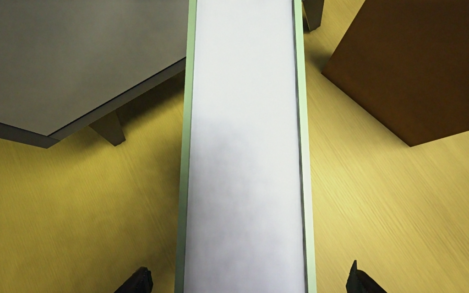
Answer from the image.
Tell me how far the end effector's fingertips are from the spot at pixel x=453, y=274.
approximately 36.4 cm

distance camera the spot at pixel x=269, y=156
approximately 7.8 cm

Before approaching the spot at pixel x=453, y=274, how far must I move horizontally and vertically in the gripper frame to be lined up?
26.6 cm to the right and 19.2 cm down

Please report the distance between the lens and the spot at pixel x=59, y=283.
approximately 32.7 cm

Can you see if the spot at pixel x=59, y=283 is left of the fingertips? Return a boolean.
true

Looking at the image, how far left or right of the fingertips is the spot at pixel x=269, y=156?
0.5 cm to the right

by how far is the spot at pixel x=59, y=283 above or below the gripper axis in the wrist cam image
22.2 cm down

